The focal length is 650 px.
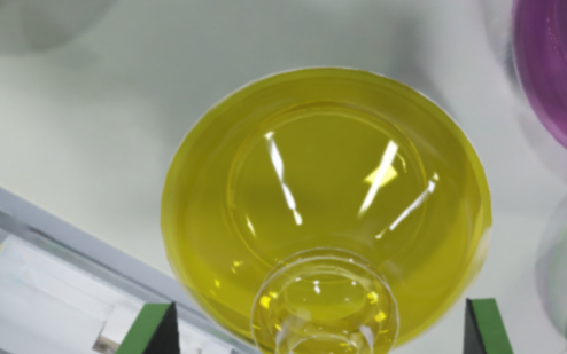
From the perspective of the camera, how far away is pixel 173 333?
189 millimetres

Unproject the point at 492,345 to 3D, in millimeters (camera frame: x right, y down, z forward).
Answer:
(54, 44, 161)

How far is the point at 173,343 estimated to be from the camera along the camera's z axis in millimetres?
189

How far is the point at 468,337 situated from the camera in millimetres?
179

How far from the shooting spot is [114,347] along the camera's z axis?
1.301 m

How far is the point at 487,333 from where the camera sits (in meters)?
0.166

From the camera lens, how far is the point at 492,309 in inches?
6.98

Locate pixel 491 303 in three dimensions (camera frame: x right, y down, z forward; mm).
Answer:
(60, 37, 181)

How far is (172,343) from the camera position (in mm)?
188

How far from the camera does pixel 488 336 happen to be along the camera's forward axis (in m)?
0.165
